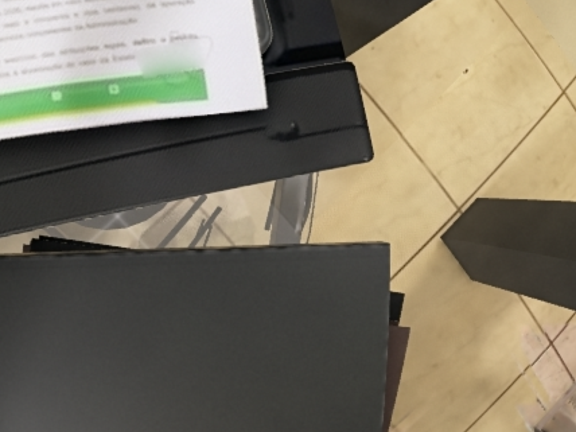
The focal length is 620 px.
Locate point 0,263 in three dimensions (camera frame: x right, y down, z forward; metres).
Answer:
(-0.195, 0.031, 0.386)

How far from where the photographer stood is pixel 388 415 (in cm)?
47.8

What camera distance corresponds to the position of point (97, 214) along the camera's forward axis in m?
0.314

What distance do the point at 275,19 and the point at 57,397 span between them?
0.292 m

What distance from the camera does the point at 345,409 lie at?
0.446 m

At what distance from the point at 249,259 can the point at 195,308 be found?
51 millimetres

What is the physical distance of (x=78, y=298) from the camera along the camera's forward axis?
0.399 meters

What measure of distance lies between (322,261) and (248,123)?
14.2 centimetres

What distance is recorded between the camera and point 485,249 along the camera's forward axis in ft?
4.151

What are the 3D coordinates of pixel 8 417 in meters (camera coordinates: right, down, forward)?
(-0.195, 0.146, 0.390)

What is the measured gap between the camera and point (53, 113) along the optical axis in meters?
0.295

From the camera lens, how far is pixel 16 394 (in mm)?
391

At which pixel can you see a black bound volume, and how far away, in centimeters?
(249, 350), 42.7 centimeters

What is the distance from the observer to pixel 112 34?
0.300m
